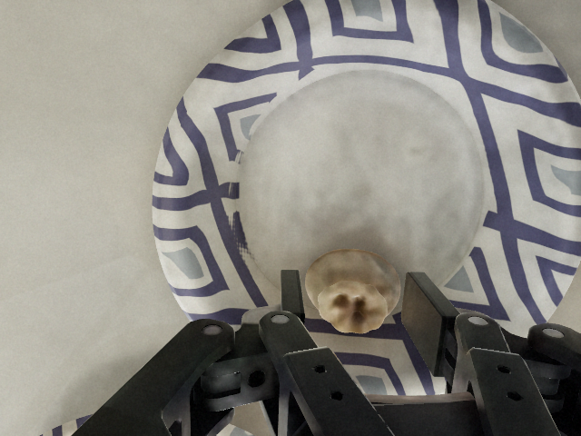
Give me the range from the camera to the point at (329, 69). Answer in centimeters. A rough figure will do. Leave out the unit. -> 15
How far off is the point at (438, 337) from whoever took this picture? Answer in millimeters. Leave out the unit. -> 132
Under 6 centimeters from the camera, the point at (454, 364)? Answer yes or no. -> no
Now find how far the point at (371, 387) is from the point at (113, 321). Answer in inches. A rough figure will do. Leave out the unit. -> 5
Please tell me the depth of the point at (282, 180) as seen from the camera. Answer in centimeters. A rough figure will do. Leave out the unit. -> 17
